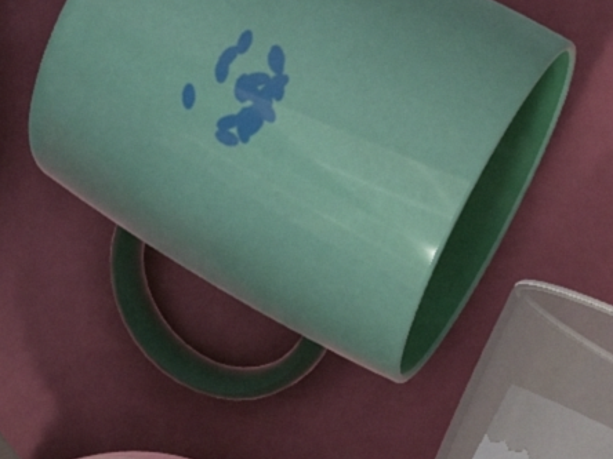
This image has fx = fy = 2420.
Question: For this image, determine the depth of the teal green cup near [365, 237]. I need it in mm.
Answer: The camera is 471 millimeters from the teal green cup near [365, 237].

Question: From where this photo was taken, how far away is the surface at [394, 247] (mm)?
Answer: About 470 millimeters.

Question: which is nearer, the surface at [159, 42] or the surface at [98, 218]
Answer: The surface at [159, 42] is closer.

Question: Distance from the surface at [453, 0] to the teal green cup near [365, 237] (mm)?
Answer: Estimated: 53 millimeters.

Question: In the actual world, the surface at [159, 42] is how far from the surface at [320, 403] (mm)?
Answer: ~108 millimeters

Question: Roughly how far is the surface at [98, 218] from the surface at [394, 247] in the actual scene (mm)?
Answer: I'd say 107 millimeters.

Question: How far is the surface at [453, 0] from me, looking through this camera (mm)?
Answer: Maybe 488 millimeters.

